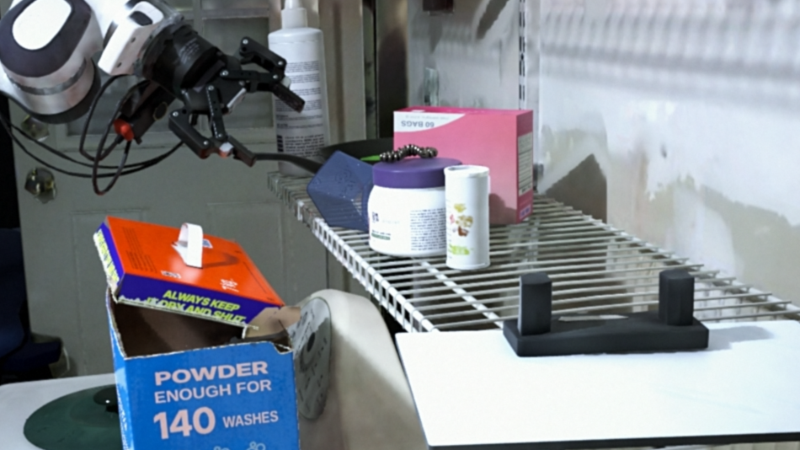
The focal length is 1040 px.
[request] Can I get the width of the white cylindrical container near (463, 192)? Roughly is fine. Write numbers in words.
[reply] Four centimetres
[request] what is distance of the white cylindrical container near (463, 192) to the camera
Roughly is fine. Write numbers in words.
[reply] Ninety-five centimetres
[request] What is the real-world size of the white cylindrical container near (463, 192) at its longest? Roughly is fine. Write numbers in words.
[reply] Nine centimetres
